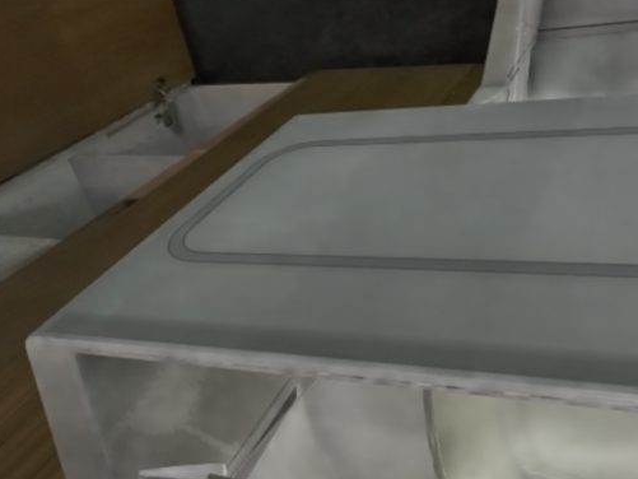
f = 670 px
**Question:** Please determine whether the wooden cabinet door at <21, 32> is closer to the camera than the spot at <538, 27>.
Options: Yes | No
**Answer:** No

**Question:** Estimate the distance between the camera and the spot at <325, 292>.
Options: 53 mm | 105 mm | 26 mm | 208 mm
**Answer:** 105 mm

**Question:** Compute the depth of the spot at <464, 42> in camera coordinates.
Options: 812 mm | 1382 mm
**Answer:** 1382 mm

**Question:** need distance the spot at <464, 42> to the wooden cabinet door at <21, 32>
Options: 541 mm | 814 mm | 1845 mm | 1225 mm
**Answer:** 814 mm

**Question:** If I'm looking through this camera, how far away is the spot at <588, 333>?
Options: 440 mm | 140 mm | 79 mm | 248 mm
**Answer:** 79 mm

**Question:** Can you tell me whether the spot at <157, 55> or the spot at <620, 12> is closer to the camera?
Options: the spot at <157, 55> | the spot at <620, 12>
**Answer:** the spot at <620, 12>

